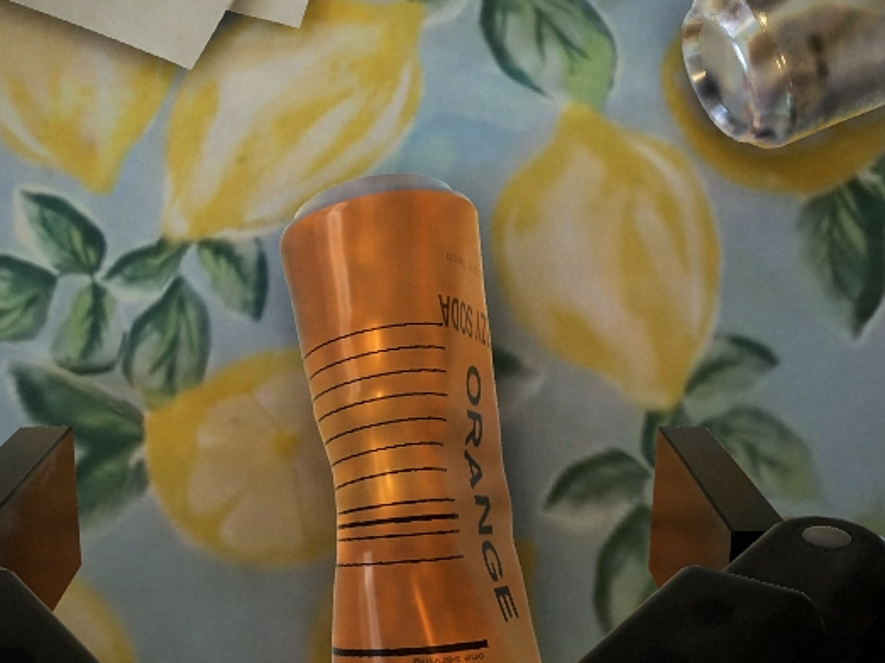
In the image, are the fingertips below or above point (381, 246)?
Below

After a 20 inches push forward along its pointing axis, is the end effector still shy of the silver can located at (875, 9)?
No

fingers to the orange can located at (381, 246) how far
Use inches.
About 5.6 inches

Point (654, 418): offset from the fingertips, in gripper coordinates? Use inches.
3.2 inches to the right / 2.0 inches down / 7.1 inches forward

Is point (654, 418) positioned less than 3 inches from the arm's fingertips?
No

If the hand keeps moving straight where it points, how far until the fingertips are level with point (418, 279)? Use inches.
About 5.5 inches

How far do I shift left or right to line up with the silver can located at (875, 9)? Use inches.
5.4 inches to the right

